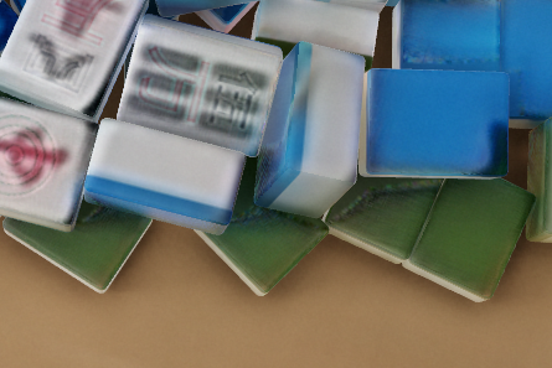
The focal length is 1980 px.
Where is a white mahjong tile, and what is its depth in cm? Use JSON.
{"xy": [68, 22], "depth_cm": 57.3}
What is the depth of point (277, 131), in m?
0.586
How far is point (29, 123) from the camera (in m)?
0.569
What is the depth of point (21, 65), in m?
0.568
